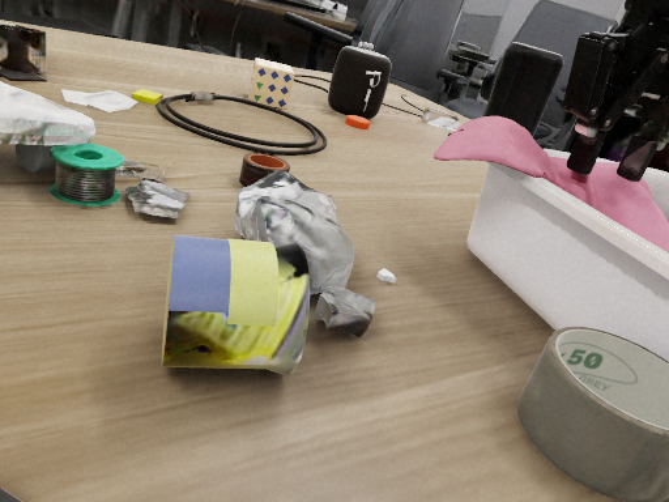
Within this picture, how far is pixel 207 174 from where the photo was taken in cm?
51.3

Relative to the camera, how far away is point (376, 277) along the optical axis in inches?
16.26

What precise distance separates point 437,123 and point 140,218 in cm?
72.7

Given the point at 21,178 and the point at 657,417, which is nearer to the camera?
the point at 657,417

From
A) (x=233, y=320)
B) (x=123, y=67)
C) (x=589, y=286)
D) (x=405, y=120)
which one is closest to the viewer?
(x=233, y=320)

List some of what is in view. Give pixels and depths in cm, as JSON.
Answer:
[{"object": "crumpled grey wrapper", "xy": [329, 264], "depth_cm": 35.4}, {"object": "green spool", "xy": [93, 188], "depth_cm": 39.6}, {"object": "blue yellow cylindrical container", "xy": [244, 297], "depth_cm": 24.6}, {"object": "black coiled cord", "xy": [160, 110], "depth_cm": 64.0}, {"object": "chair", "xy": [310, 26], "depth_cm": 163.5}]

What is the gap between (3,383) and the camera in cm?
23.6

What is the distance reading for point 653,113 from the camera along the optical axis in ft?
1.48

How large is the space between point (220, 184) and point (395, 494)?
0.34m

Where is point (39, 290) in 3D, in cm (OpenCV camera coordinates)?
(-16.1, 2.2, 29.9)

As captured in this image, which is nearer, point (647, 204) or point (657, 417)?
point (657, 417)

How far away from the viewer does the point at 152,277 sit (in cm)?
33.7

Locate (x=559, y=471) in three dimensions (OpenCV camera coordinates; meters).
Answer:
(0.113, 0.111, 0.275)

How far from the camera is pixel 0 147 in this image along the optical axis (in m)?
0.45

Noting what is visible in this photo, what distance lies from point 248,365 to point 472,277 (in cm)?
25.1

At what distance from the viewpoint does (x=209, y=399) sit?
259mm

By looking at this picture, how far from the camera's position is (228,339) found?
24.7 cm

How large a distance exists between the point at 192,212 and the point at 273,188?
0.08 meters
